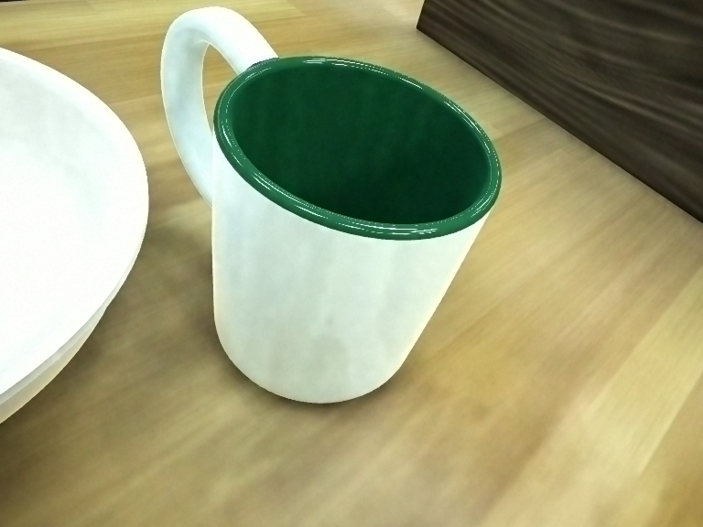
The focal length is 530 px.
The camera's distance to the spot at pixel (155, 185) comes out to 23 centimeters.
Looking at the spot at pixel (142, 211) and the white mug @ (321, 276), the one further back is the spot at pixel (142, 211).
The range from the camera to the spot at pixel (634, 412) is 20 centimeters.
